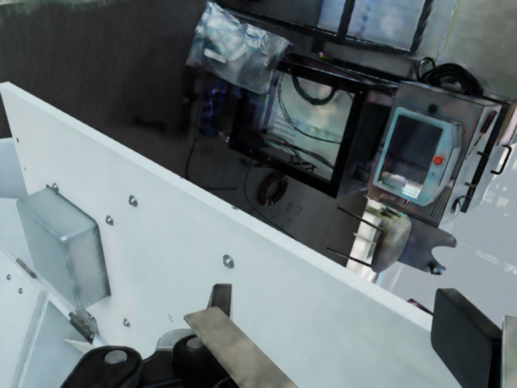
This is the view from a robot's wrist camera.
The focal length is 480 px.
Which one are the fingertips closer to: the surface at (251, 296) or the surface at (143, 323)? surface at (251, 296)
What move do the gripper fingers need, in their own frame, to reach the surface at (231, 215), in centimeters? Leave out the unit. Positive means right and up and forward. -3.9, +0.6, +9.9
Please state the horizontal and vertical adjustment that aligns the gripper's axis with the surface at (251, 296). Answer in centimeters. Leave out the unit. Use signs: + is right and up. -2.8, -4.4
